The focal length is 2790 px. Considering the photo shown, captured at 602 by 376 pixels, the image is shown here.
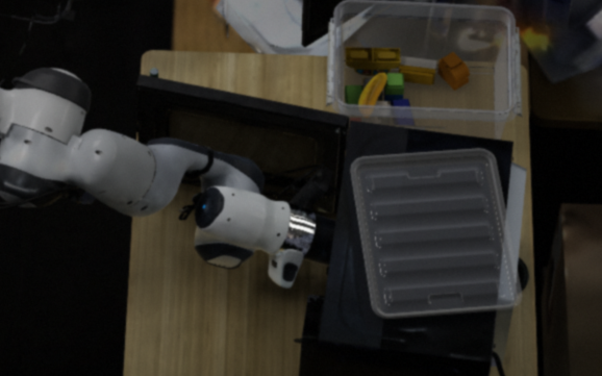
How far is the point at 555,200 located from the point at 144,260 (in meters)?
1.454

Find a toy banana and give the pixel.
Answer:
(366, 98)

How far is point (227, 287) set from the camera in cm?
463.3

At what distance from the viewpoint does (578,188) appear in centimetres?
589.2

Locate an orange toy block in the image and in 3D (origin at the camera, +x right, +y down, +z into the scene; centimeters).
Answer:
[452, 66], at (26.4, -21.2, 486.4)

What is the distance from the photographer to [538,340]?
4676 millimetres

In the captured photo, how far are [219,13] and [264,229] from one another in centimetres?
87.2

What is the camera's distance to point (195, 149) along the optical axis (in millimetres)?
4415

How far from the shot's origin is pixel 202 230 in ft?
14.459

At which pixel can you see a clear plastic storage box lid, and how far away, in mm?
[439, 267], 4357 mm

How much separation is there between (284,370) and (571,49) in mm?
981

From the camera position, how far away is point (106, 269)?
5720 millimetres

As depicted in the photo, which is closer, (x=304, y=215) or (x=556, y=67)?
(x=304, y=215)

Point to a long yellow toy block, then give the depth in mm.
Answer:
(371,66), 4872 mm

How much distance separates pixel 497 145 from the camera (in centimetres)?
450.9

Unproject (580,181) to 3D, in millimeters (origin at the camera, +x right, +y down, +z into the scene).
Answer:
(591, -13, 5901)

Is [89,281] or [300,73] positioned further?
[89,281]

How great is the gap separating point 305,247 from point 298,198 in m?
0.115

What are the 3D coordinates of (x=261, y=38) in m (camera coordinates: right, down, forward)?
(-0.072, -0.276, 5.144)

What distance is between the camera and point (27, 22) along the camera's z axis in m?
6.086

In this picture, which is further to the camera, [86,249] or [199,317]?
[86,249]
